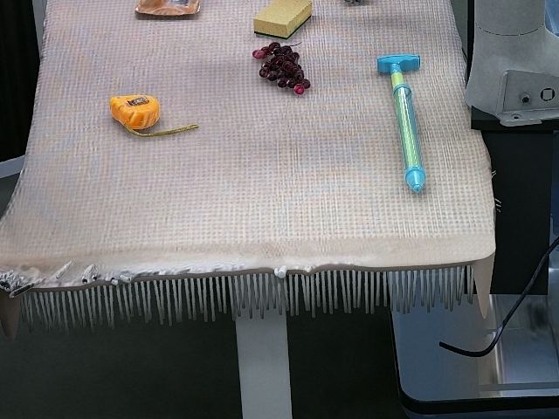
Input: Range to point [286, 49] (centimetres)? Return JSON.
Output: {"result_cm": 319}
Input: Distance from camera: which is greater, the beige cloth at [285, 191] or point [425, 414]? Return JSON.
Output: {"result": "point [425, 414]"}
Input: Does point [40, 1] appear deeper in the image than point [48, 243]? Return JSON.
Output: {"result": true}
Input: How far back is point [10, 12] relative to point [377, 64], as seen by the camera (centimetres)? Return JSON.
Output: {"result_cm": 92}
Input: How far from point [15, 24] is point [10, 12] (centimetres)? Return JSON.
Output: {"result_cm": 3}
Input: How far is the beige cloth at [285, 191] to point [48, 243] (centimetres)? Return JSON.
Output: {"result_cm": 37}
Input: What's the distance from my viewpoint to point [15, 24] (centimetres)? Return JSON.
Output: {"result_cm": 411}
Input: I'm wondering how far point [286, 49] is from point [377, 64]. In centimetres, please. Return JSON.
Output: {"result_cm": 16}
